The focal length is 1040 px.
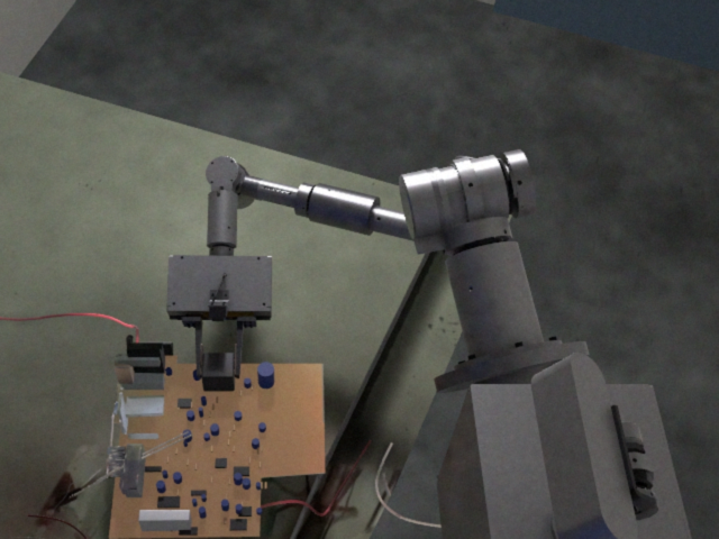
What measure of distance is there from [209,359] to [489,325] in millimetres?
532

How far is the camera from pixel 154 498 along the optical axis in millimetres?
1406

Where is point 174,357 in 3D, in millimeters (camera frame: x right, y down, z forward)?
(-271, 129, 1533)

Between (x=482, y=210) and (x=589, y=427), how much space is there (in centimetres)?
39.1

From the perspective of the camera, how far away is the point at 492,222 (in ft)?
3.656

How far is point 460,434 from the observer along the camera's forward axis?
3.391ft

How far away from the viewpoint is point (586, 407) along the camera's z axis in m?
0.788

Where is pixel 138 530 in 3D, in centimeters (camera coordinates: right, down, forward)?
(-29.1, 34.4, 137.8)

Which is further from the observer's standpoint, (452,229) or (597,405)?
(452,229)

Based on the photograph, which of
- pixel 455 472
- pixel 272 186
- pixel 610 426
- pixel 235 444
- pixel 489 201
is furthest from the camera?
pixel 272 186

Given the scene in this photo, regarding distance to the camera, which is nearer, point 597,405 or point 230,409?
point 597,405

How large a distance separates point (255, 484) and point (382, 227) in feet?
1.339

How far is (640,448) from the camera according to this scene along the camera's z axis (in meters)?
0.821

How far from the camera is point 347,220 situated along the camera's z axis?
1529mm

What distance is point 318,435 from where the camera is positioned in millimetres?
1473

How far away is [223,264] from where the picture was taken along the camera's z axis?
4.953 ft

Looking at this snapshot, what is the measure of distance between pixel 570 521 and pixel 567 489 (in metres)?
0.024

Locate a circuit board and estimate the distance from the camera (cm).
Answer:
[283,434], 147.1 cm
